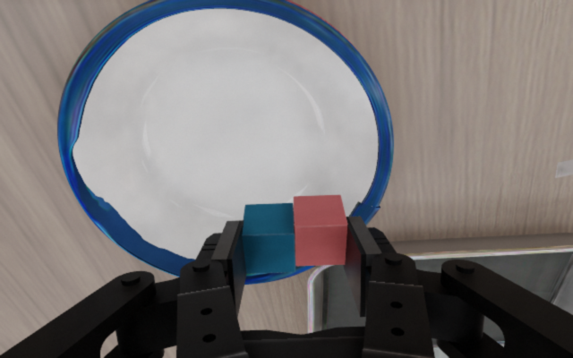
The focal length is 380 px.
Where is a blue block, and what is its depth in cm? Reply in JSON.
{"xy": [261, 246], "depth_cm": 14.6}
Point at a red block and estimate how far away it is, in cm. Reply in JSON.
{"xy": [317, 220], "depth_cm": 14.4}
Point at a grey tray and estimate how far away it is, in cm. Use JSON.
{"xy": [474, 242], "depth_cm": 23.7}
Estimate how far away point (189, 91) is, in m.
0.180
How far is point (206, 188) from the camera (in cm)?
20.8
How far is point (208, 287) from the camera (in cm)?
9.9
